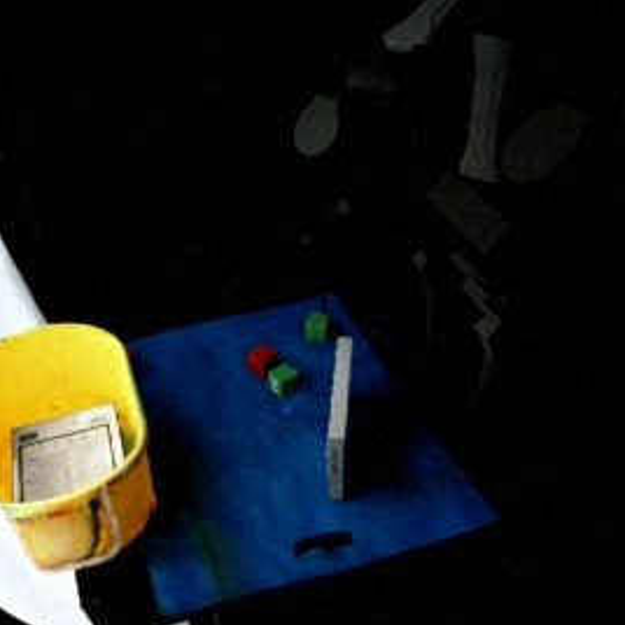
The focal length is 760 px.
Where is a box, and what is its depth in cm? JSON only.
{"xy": [341, 402], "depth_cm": 83.9}
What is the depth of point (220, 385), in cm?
103.6
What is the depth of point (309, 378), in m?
1.026
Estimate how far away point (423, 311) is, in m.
1.304
